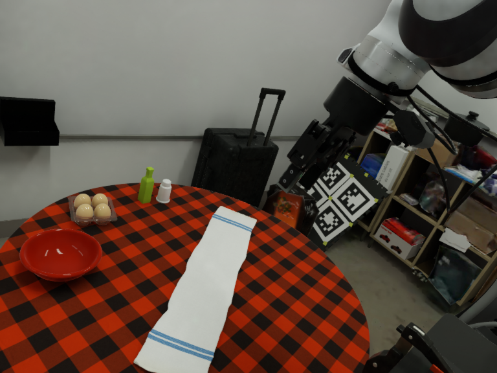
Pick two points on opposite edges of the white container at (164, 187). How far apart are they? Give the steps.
Physical size ~ 8.0 cm
Endpoints: (162, 203), (166, 178)
Size in pixels = sqrt((166 - 162)**2 + (203 - 178)**2) = 25 px
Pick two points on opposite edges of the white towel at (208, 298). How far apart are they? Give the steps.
Physical size ~ 13.7 cm
Endpoints: (177, 282), (227, 309)
Size in pixels = sqrt((227 - 177)**2 + (309 - 282)**2) = 57 px
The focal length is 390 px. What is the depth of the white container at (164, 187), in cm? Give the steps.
Distance = focal length * physical size / size in pixels = 390 * 8.0 / 25 = 124.8 cm
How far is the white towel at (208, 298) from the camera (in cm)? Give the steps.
Distance = focal length * physical size / size in pixels = 390 * 13.7 / 57 = 93.7 cm
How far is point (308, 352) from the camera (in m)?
0.87
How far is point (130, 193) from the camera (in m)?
1.23
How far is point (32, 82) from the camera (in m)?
1.63
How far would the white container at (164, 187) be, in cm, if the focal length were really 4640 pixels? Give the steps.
Distance = focal length * physical size / size in pixels = 4640 * 8.0 / 25 = 1484.8 cm
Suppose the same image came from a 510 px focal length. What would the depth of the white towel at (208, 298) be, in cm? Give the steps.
Distance = focal length * physical size / size in pixels = 510 * 13.7 / 57 = 122.6 cm
